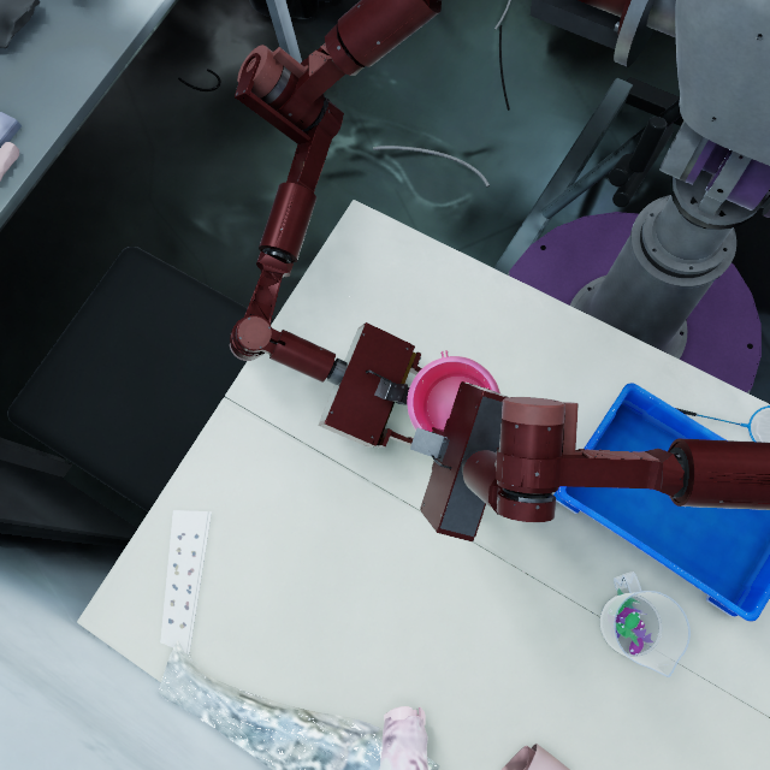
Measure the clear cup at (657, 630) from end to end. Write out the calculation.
Physical size ≈ 11.9 cm
Opposite edges: (608, 601), (686, 648)
Apparent size = √((686 - 608)² + (648 - 601)²) = 91 px
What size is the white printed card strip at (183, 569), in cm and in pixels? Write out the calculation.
Physical size ≈ 19.9 cm
Opposite edges: (171, 647), (192, 511)
Apparent size = √((192 - 171)² + (647 - 511)²) = 138 px
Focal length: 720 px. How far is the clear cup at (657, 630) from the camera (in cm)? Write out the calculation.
Distance from the camera = focal length × physical size / apparent size = 720 × 11.9 / 91 = 94.2 cm
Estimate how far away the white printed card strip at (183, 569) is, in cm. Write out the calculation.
Distance from the camera = focal length × physical size / apparent size = 720 × 19.9 / 138 = 103.8 cm
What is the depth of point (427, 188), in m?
2.034
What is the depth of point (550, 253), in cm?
160.3
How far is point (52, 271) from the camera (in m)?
2.076
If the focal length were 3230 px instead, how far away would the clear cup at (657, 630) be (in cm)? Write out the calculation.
Distance from the camera = focal length × physical size / apparent size = 3230 × 11.9 / 91 = 422.4 cm
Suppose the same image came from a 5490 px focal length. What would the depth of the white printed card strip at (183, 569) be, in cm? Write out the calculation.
Distance from the camera = focal length × physical size / apparent size = 5490 × 19.9 / 138 = 791.7 cm
